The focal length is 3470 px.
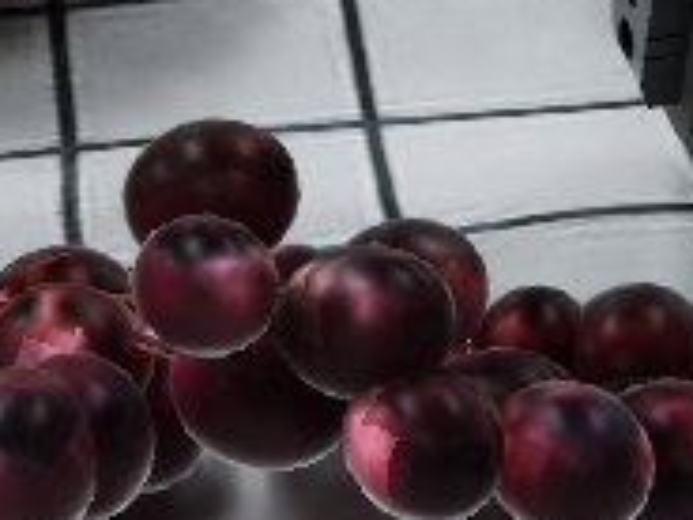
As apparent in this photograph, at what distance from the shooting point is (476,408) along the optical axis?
0.427 meters

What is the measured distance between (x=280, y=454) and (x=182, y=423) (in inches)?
0.58

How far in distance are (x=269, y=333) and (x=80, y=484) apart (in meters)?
0.032

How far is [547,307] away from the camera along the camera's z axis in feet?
1.524

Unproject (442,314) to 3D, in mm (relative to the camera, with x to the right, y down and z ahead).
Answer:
(12, 7, 431)

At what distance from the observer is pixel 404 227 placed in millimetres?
450

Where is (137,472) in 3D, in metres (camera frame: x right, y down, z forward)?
(-0.026, 0.027, 0.435)

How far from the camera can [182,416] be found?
1.459 feet

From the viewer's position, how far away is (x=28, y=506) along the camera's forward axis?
0.423 metres

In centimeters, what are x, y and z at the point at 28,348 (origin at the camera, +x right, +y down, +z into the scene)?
(-4.1, 1.1, 44.8)

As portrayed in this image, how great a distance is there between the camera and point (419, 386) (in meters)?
0.428

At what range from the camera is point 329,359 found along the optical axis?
0.430m

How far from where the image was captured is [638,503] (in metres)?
0.428

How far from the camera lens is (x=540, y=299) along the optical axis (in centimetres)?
46.5
